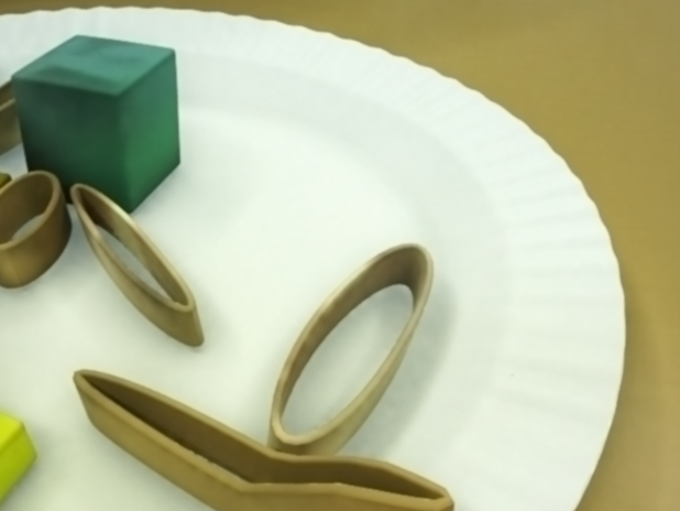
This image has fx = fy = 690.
The distance from the camera to the point at <237, 116> is 8.5 in.
From the camera's viewpoint, the farther of the point at <399, 87> and the point at <10, 317> is the point at <399, 87>.
The distance between the camera and the point at <535, 252> comes out to 5.9 in.
Measured from the camera, the rubber band seen at <19, 272> is 6.0 in away.
